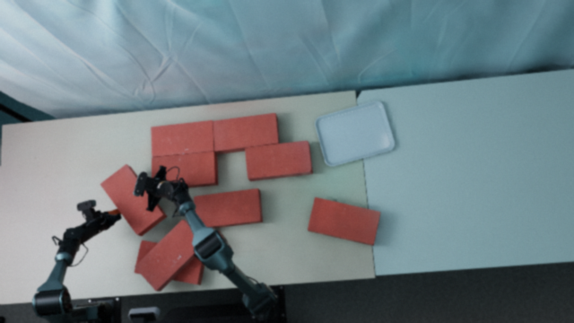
camera depth of the light blue tray located at (352, 139) ... 2.38 metres.
camera range to point (34, 248) ... 2.44 metres.
point (402, 103) compared to point (459, 319), nearer ... Point (402, 103).
sensor-to-red brick located at (234, 133) distance ... 2.39 metres.
deeper object, point (296, 300) vs point (305, 252) ... Point (296, 300).
point (533, 35) depth value ... 2.11 metres.
straight-line distance the light blue tray located at (352, 139) to the red brick located at (234, 133) ... 0.43 metres.
